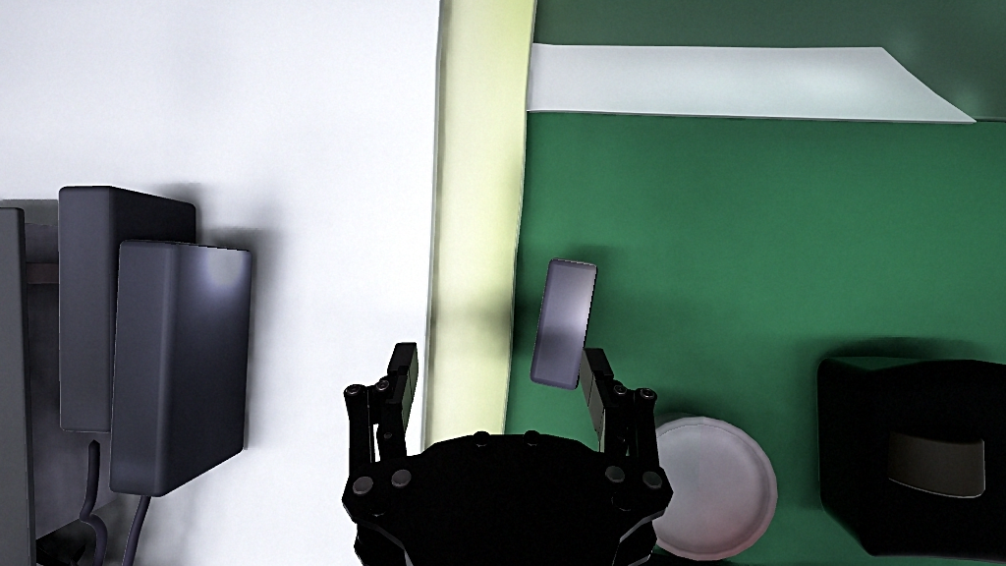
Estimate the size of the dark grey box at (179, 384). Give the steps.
True size: about 13.6 cm
Opposite edges: (174, 490), (186, 242)
Size in the image = sqrt((186 - 174)^2 + (490 - 242)^2) = 248 px
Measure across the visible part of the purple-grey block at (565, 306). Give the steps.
True size: about 7.3 cm
Opposite edges: (552, 387), (574, 260)
Size in the image = sqrt((574 - 552)^2 + (387 - 260)^2) = 129 px
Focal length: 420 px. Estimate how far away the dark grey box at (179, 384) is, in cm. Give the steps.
Depth = focal length * true size / size in the image = 420 * 13.6 / 248 = 23.0 cm
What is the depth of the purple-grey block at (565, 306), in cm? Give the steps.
Depth = focal length * true size / size in the image = 420 * 7.3 / 129 = 23.8 cm
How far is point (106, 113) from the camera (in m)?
0.30
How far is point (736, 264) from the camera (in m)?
0.29
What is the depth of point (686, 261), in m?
0.30
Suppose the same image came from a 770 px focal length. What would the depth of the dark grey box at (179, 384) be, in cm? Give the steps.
Depth = focal length * true size / size in the image = 770 * 13.6 / 248 = 42.2 cm
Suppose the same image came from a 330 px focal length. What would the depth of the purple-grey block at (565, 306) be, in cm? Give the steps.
Depth = focal length * true size / size in the image = 330 * 7.3 / 129 = 18.7 cm
